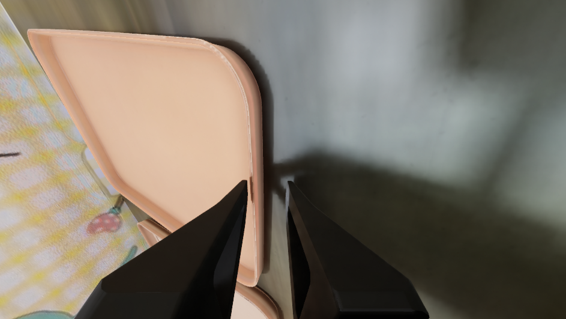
Please report the distance between the lens and pixel (166, 182). Measure in centimetres. Format: JSON
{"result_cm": 21.7}

Which is closer to where the photo was taken from, pixel (66, 66) or the orange tray at (176, 117)? Format: JSON
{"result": "orange tray at (176, 117)"}

how far between the orange tray at (176, 117) and pixel (113, 180)
Measure in centimetres. Format: JSON
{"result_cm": 25.6}

